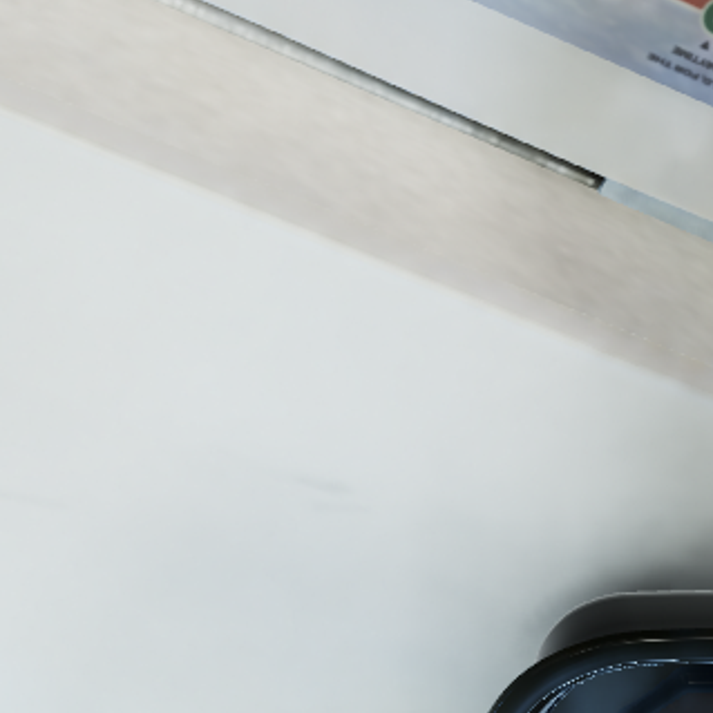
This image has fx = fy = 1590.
Work out how far point (550, 461) is from the camera's viewpoint. Its depth is about 35.9 centimeters.
Work out how far point (445, 305) is from the camera's viewpoint. Its depth is about 34.1 centimeters.
Work out how far point (264, 396) is from the camera's viewpoint. Its depth is about 35.0 centimeters.
Work out how far point (387, 349) is from the camera's viewpoint. Its depth is about 34.5 centimeters.
Work out how far point (211, 61) is from the camera's viewpoint. Its depth is about 45.7 centimeters.
Work out how far point (360, 101) is from the camera's viewpoint. Its depth is about 48.6 centimeters.
Taking depth into account, what's the distance between point (211, 61) and point (387, 349)? 14.7 centimeters or so.
How far is point (273, 249) from me, looking through this camera? The camera is 33.4 centimeters from point (273, 249).
